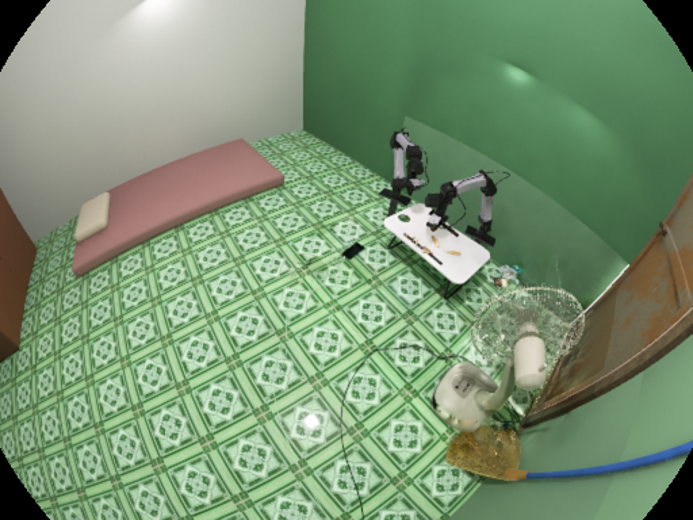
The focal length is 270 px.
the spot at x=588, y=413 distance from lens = 58.8 centimeters
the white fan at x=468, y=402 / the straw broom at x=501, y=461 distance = 32.5 centimeters
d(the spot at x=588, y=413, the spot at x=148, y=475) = 182.2 centimeters
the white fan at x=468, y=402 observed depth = 103.1 centimeters
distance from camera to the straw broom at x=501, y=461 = 76.3 centimeters
